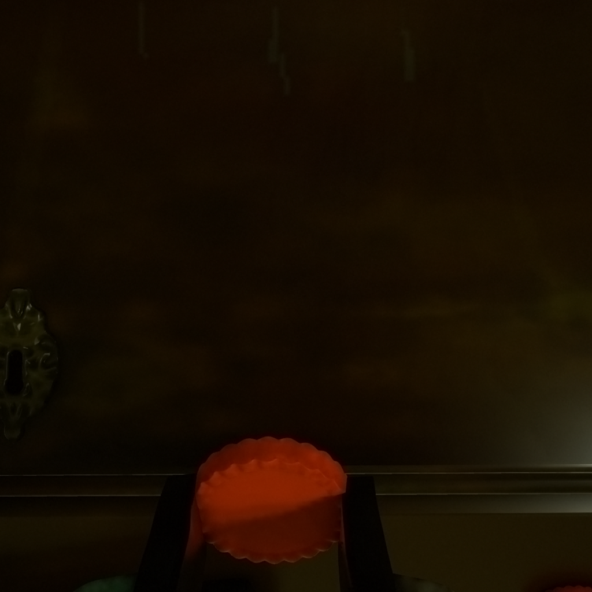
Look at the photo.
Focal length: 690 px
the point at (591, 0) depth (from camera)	26cm
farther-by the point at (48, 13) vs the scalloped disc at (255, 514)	12cm
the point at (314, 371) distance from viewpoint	24cm
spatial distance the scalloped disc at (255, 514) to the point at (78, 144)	17cm
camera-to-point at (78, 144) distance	26cm
